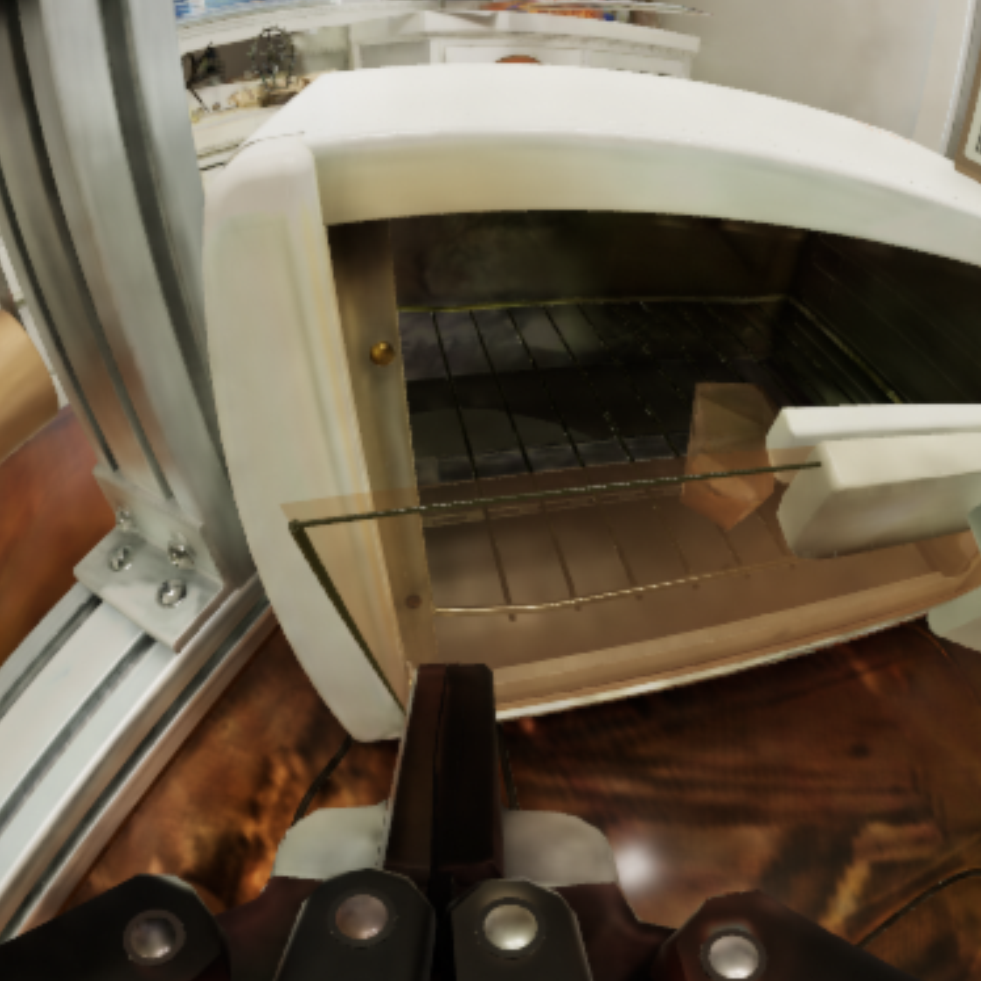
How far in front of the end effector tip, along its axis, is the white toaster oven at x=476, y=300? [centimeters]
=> 26.3 cm
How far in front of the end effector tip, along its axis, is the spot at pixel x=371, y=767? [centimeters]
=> 8.9 cm
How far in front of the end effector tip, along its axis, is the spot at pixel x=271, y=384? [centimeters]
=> 1.7 cm
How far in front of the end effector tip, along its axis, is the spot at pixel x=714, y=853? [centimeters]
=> 5.3 cm
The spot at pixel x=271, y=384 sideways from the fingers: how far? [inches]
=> 1.1 in to the left
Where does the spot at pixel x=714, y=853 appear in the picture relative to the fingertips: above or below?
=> below
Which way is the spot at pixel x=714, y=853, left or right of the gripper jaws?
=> right
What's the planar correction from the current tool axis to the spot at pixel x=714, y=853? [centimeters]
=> 9.1 cm to the right, 12.1 cm down
